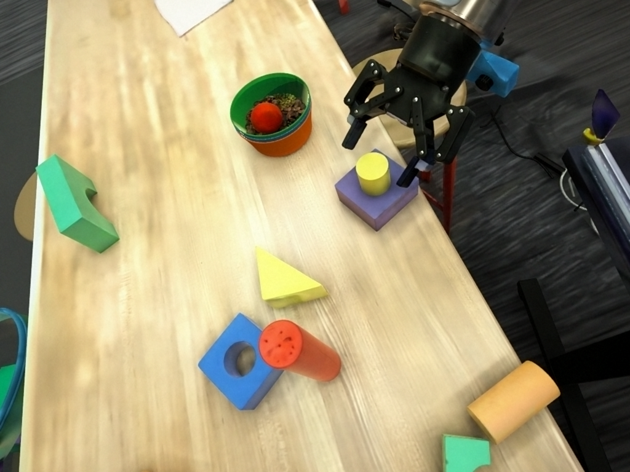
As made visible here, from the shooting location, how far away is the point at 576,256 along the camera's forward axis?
4.383 ft

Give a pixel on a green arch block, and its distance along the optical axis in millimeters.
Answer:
[85,222], 512 millimeters

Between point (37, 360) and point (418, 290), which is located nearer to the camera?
point (418, 290)

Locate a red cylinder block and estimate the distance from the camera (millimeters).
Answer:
[325,362], 350 millimeters

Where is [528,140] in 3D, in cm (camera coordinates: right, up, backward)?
(91.6, 41.1, -157.9)

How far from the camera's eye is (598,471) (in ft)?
3.31

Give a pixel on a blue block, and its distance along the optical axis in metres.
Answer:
[216, 365], 0.411 metres

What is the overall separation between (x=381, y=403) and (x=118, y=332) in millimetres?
359

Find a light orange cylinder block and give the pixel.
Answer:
[530,386]

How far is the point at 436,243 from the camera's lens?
17.80 inches

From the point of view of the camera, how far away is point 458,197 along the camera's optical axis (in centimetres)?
153.9

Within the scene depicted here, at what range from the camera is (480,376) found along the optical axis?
0.38 m

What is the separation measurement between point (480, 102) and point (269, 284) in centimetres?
167.0

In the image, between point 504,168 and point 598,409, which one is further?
point 504,168

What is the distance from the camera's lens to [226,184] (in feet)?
1.86

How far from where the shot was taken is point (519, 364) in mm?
379

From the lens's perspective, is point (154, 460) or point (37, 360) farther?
point (37, 360)

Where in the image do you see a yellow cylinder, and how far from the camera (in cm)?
[378, 167], 42.8 cm

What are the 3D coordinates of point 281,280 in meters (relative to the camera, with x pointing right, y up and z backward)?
(-0.040, -0.053, -0.435)

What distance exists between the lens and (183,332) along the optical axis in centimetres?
47.9

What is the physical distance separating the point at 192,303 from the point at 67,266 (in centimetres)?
23.7

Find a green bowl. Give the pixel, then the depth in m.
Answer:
(240, 109), 0.557 m

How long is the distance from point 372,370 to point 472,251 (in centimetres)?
116.5
